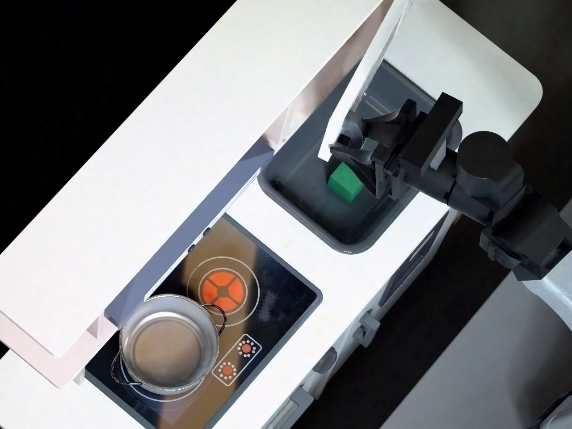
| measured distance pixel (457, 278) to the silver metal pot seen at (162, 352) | 0.78 metres. |
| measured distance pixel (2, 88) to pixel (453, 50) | 0.82 metres. |
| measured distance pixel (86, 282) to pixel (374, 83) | 0.71 metres. |
